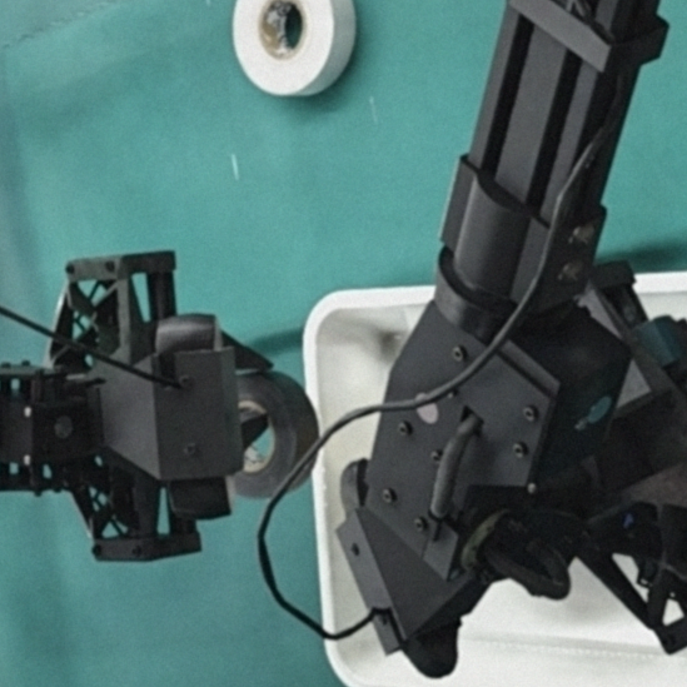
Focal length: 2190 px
(1) Tell me the distance from the viewpoint to the point at <195, 487>. Use cm. Number only.
Solution: 97.3
(2) Tell me the distance from the viewpoint to the point at <274, 429>. Use cm. Number only.
Solution: 113.5
(3) Tell me the distance from the viewpoint to the point at <587, 587>. Use cm. Number only.
Solution: 115.9
(4) Tell me the distance from the viewpoint to the point at <49, 173>. Use cm. Number only.
Solution: 139.6
(5) Tell me the distance from the viewpoint to the point at <71, 283>. Use cm. Number only.
Solution: 107.8
(6) Tell me the distance from the viewpoint to the point at <65, 314>. Use cm. Number only.
Solution: 108.1
(7) Check whether the distance from the camera to the point at <68, 514> is below 200 centimeters. (Y/N)
Solution: Y
